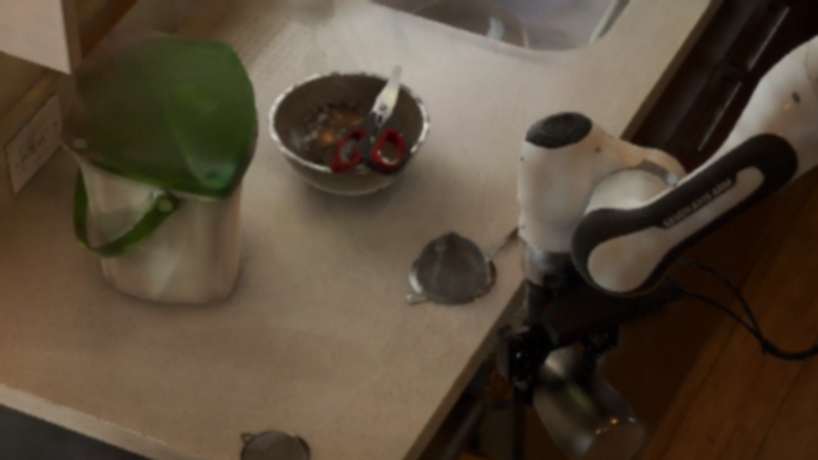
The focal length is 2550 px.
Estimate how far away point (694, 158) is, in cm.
371.6
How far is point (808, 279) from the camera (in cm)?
443.1
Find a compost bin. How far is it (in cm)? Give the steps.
Location: (169, 198)
Edge pixels: (134, 294), (174, 34)
Size in the image = √((174 - 134)² + (294 - 34)²) = 263 px
Real size ≈ 31.1 cm
Depth = focal length · real size / size in the image = 2550 · 31.1 / 263 = 301.5 cm
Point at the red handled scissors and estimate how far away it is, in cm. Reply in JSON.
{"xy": [362, 131], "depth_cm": 311.3}
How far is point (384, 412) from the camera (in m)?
2.904
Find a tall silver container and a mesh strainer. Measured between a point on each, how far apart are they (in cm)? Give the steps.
Tall silver container: at (587, 401), depth ≈ 276.5 cm
Mesh strainer: at (462, 277), depth ≈ 302.3 cm
Gap across the image ≈ 20.5 cm
Depth gap = 302.3 - 276.5 = 25.8 cm
Distance = √(gap across the image² + depth gap²) = √(20.5² + 25.8²) = 33.0 cm
